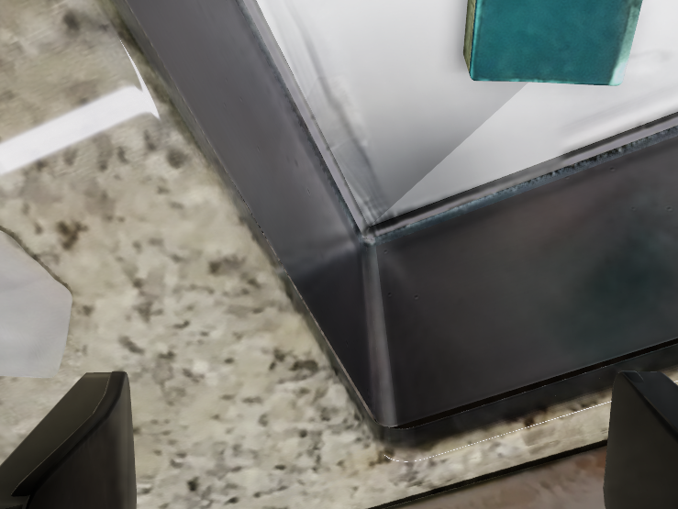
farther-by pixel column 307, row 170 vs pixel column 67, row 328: 102 mm.
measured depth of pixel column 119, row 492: 87 mm.
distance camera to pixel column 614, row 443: 99 mm.
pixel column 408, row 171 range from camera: 393 mm.
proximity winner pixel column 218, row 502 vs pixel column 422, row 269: Pixel column 218, row 502.
